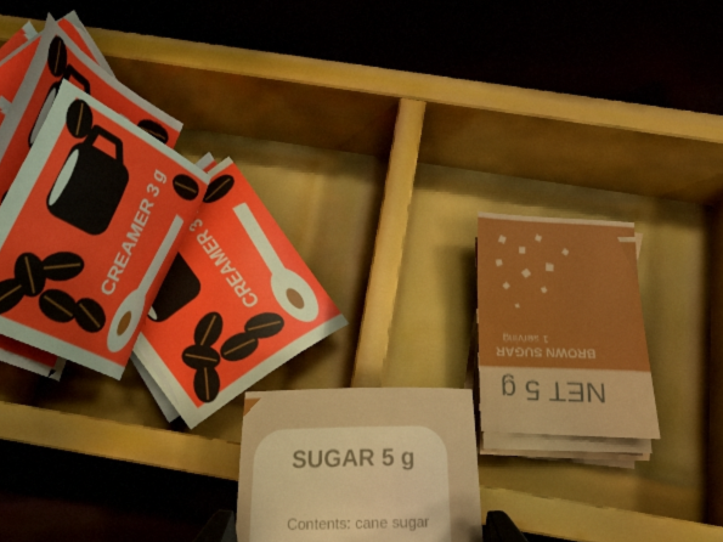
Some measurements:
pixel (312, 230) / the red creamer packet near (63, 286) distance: 0.08 metres
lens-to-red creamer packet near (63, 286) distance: 0.16 metres
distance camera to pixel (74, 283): 0.17 metres
